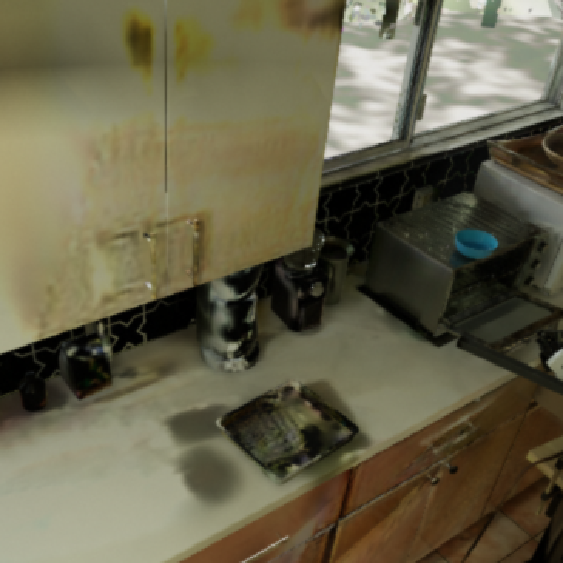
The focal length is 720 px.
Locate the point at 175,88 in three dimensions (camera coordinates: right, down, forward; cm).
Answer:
(-18.2, -32.5, 124.0)

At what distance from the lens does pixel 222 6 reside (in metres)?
1.225

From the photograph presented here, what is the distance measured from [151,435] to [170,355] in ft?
1.017

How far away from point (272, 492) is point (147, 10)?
1037 mm

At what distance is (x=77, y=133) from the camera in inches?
45.69

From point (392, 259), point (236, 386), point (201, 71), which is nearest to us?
point (201, 71)

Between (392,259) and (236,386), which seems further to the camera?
(392,259)

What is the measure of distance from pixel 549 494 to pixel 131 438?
3.757 ft

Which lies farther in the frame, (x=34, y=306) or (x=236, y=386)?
(x=236, y=386)

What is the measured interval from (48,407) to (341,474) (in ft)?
2.478

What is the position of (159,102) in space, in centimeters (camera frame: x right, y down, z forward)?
(-20.8, -30.1, 123.3)

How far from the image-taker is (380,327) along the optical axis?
217.7 cm

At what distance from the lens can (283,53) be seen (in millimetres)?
1353

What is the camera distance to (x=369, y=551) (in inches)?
83.41

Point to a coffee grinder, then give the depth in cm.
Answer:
[303, 307], 206.5 cm

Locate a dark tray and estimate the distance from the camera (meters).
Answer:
(281, 452), 1.715 meters

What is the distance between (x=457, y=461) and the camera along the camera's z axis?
2.174m

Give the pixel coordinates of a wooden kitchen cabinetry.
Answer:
(475, 412)

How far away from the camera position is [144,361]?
6.382ft

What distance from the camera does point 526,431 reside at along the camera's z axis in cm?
241.6
